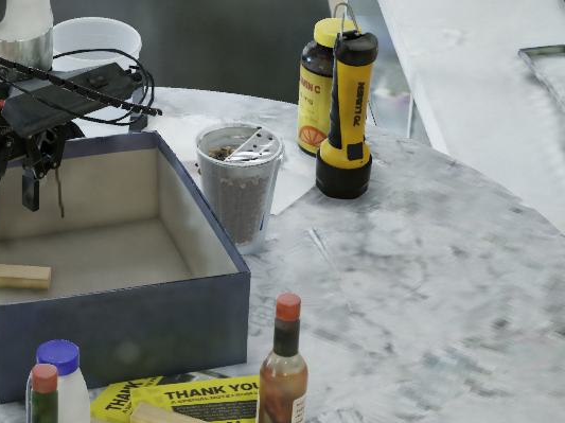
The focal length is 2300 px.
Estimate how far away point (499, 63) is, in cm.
334.1
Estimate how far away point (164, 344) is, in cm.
237.3
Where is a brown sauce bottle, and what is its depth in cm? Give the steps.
Location: (287, 366)
Edge pixels: (265, 357), (305, 360)
Apparent span = √((305 − 265)² + (360 − 357)²) = 40 px
Real span ≈ 3.9 cm
Distance = focal length × real span / apparent span = 2300 × 3.9 / 40 = 224.2 cm
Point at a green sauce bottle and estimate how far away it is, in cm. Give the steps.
Location: (43, 406)
Edge pixels: (30, 406), (58, 406)
Apparent span = 58 − 30 = 28 px
Real span ≈ 2.5 cm
Distance = focal length × real span / apparent span = 2300 × 2.5 / 28 = 205.4 cm
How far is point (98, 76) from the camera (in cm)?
229.5
